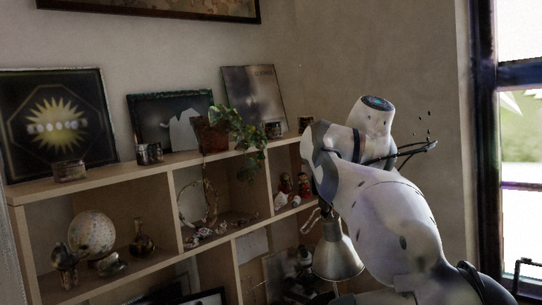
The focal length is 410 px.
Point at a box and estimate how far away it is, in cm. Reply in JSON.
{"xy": [68, 171], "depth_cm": 103.8}
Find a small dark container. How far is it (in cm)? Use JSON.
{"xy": [149, 157], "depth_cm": 120.0}
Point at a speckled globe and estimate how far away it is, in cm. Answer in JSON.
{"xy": [94, 223], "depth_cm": 113.6}
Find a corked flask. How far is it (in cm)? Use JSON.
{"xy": [140, 243], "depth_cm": 119.2}
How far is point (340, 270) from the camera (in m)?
1.05
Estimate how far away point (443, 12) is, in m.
1.49
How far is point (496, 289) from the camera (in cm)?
43.3
